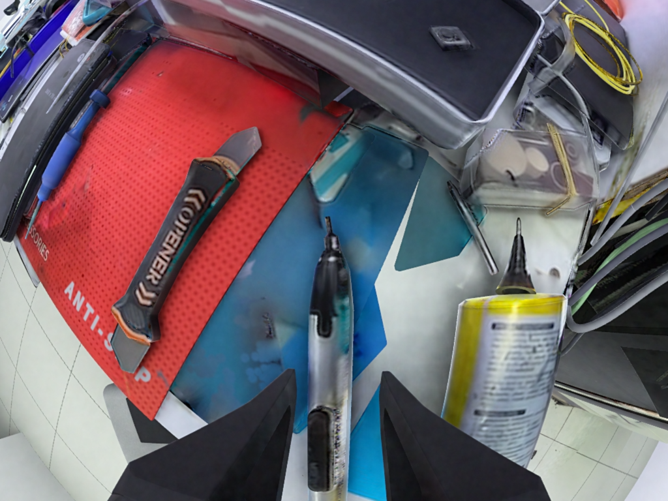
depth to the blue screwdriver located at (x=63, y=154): 126 mm.
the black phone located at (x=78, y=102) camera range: 128 mm.
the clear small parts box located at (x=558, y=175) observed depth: 108 mm.
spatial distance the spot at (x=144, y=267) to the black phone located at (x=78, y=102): 144 mm.
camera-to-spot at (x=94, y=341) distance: 119 mm.
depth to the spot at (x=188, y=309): 121 mm.
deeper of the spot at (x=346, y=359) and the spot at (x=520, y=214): The spot at (x=520, y=214).
